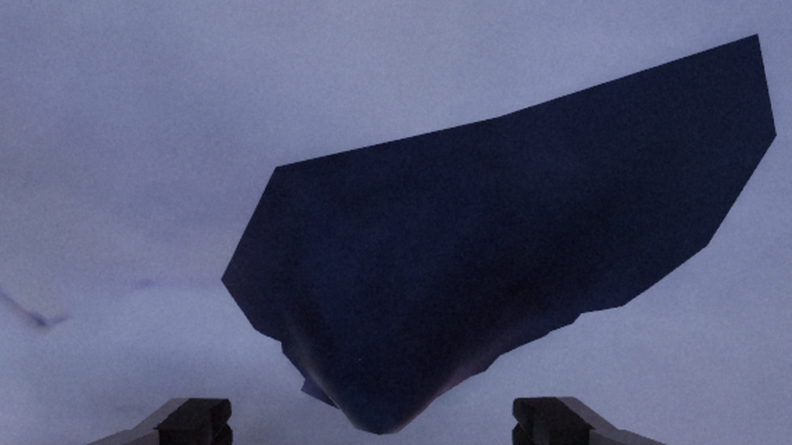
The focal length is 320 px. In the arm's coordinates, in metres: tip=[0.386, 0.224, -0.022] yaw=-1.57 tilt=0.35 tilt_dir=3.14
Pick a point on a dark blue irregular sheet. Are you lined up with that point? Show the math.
Dark blue irregular sheet: at (418, 272)
Spot straight below the gripper: (369, 348)
Gap right in the picture ≈ 0.018 m
Gap up in the picture ≈ 0.024 m
Picture right, in the arm's axes = (cos(yaw), sin(yaw)) = (cos(-1.57), sin(-1.57)) = (0.001, -1.000)
Picture up, in the arm's axes = (-sin(yaw), cos(yaw)) = (1.000, 0.001)
Move = gap right × picture right + gap up × picture up = 0.018 × (0.001, -1.000) + 0.024 × (1.000, 0.001) = (0.024, -0.018) m
New position = tip + move = (0.386, 0.224) + (0.024, -0.018) = (0.410, 0.206) m
Length of the move = √(0.024² + (-0.018)²) = 0.030 m
Lined up (within 0.02 m)? 0.030 ≥ 0.02, so no
